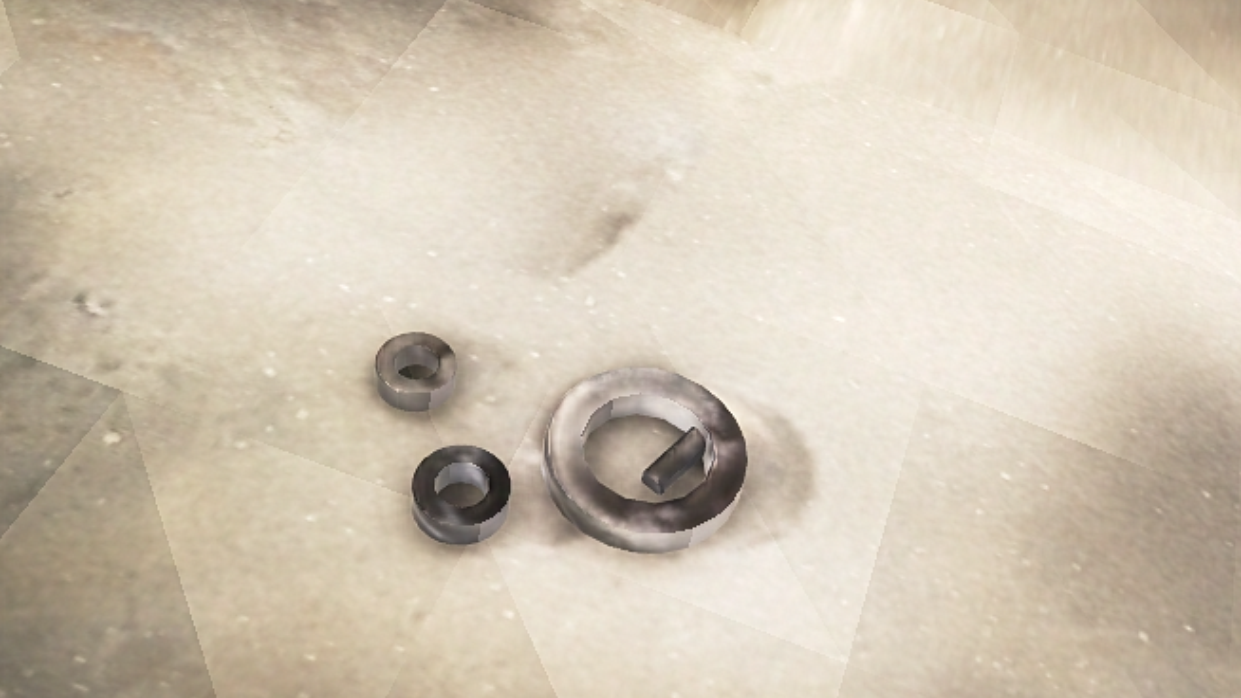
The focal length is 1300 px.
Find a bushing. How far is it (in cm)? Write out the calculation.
Pixel: (403, 349)
Endpoints: (375, 371), (457, 371)
Size in the image = 457 − 375 = 82 px
Real size ≈ 2.6 cm
Depth = focal length × real size ÷ size in the image = 1300 × 2.6 ÷ 82 = 41.2 cm
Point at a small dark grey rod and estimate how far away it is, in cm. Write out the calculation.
Pixel: (678, 452)
Endpoints: (648, 487), (702, 436)
Size in the image = √((702 − 648)² + (487 − 436)²) = 74 px
Real size ≈ 2.5 cm
Depth = focal length × real size ÷ size in the image = 1300 × 2.5 ÷ 74 = 43.9 cm
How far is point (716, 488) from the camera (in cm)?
41.0
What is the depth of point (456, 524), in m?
0.386
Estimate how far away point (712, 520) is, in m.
0.405
